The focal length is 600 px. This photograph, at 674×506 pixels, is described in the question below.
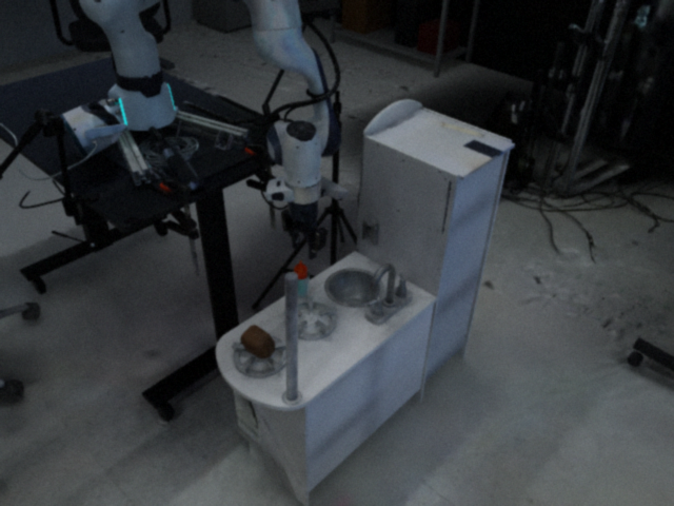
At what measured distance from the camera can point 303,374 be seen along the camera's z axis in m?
1.401

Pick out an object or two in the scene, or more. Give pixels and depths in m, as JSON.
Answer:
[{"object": "office chair", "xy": [26, 308], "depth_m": 2.094}, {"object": "brown toy", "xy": [254, 345], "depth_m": 1.359}, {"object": "grey burner grate", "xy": [309, 318], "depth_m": 1.534}, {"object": "white curved panel", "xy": [397, 109], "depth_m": 1.610}]

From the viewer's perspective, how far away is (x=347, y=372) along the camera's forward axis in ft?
4.657

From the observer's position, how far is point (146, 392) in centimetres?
179.3

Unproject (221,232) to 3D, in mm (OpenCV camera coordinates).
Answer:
(-324, -58, 1670)

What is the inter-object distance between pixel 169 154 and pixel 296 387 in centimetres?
66.2

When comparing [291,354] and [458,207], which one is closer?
[291,354]

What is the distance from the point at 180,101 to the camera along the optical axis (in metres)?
1.874

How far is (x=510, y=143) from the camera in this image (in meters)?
1.536

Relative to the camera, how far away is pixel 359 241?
1.758 meters

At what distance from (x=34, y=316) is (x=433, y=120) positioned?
155.0 cm

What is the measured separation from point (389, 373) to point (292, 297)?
585 mm

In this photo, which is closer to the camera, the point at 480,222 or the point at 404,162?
the point at 404,162

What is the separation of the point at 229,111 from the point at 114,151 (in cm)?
38.9

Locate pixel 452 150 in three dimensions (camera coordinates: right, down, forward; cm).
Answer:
(29.1, -25.9, 150.3)

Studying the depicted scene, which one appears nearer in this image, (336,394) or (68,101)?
(336,394)

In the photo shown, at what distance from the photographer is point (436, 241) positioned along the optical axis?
60.57 inches

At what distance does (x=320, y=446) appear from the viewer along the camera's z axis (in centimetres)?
150.8
